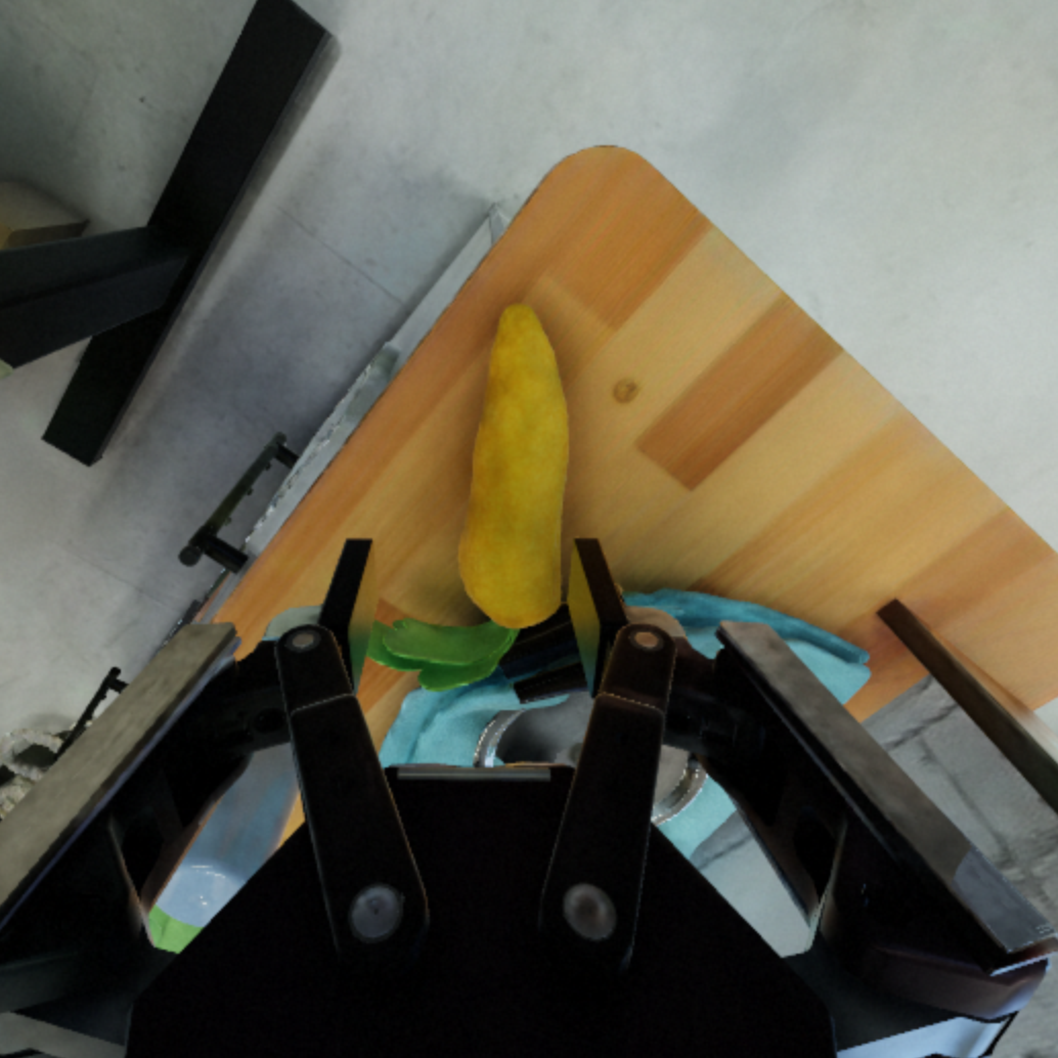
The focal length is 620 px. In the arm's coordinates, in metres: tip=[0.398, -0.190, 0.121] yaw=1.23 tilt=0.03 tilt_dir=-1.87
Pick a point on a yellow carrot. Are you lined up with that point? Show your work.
Yellow carrot: at (512, 441)
Going straight down, the gripper lands at: (474, 514)
Error right in the picture ≈ 0.011 m
Error up in the picture ≈ 0.026 m
Picture right, in the arm's axes = (cos(yaw), sin(yaw)) = (cos(1.23), sin(1.23)) = (0.334, 0.942)
Picture up, in the arm's axes = (-sin(yaw), cos(yaw)) = (-0.942, 0.334)
Move = error right · picture right + error up · picture up = 0.011 · (0.334, 0.942) + 0.026 · (-0.942, 0.334) = (-0.021, 0.019) m
Goal = tip + move = (0.398, -0.190) + (-0.021, 0.019) = (0.377, -0.171) m
Length of the move = √((-0.021)² + 0.019²) = 0.028 m
Lined up (within 0.02 m)? 0.028 ≥ 0.02, so no
